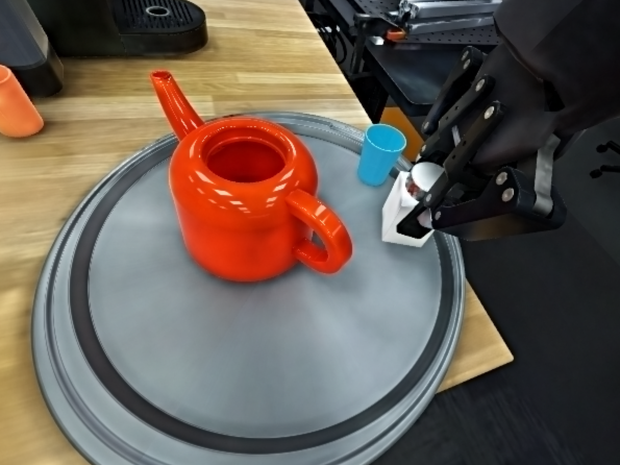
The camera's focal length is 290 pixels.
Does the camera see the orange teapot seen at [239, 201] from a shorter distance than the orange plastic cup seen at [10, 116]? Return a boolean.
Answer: true
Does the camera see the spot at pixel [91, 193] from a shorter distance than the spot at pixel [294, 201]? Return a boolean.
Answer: false
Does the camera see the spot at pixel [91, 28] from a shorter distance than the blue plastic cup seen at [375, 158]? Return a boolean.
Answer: false
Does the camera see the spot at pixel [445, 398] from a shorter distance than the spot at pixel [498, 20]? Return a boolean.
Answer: false
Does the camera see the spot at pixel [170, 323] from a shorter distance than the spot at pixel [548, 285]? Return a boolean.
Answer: true
